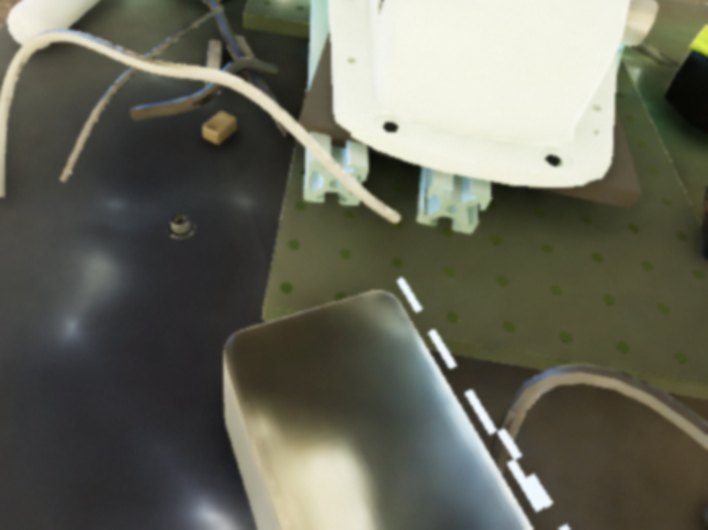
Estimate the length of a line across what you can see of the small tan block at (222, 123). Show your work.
Actual span ≈ 2.1 cm
Endpoints: (206, 138), (233, 115)
Apparent span = sqrt((233 - 206)^2 + (138 - 115)^2) = 35 px
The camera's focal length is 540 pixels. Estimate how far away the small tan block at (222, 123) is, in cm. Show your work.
Distance from the camera = focal length * actual span / apparent span = 540 * 2.1 / 35 = 32.4 cm
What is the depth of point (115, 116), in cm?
33.4
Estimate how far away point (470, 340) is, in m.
0.237
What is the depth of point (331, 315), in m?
0.182
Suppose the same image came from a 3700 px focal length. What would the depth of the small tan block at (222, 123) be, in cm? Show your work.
Distance from the camera = focal length * actual span / apparent span = 3700 * 2.1 / 35 = 222.0 cm
